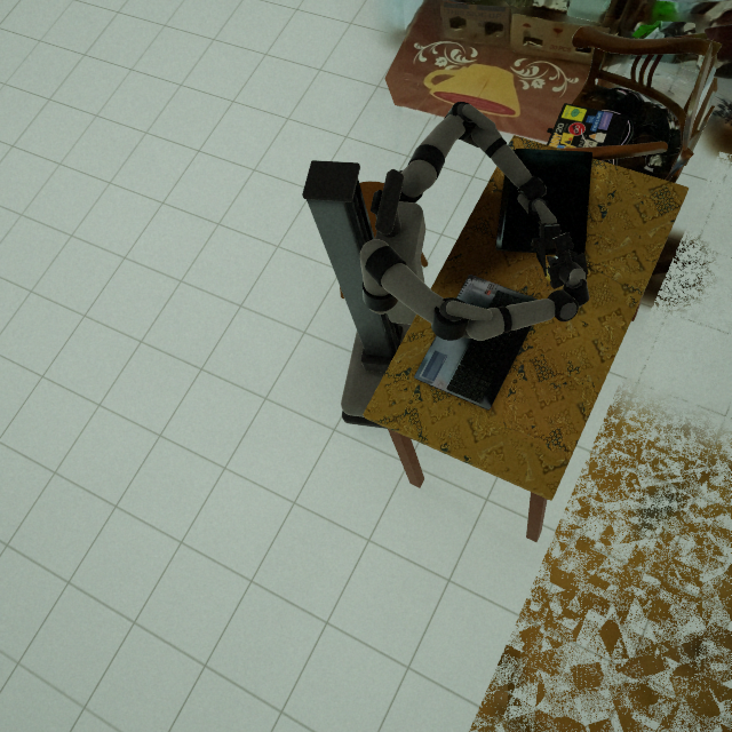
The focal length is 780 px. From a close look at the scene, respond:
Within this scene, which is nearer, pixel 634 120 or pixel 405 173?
pixel 405 173

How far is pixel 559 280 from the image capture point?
2.040 m

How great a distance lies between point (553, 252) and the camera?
7.188ft

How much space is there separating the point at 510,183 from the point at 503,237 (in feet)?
0.634

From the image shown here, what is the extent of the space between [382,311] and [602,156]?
0.949 metres

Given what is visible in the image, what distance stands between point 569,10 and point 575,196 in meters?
1.568

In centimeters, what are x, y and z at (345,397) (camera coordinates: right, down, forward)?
(-7.2, 11.4, 282.1)

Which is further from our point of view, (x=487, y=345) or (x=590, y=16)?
(x=590, y=16)

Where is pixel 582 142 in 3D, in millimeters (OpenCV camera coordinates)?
(786, -811, 2829)

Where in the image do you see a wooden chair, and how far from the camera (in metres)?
(675, 45), 2.592 metres

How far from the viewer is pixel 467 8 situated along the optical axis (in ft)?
11.661

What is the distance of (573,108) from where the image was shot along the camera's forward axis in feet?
9.502

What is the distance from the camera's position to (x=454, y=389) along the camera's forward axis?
2156 mm

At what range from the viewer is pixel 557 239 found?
1969 millimetres

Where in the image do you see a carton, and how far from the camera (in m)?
(454, 22), 3.613 m

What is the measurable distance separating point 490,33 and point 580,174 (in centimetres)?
156.6

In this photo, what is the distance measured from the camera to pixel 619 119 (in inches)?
111.80

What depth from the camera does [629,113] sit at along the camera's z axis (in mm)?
2888

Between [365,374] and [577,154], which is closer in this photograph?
[577,154]
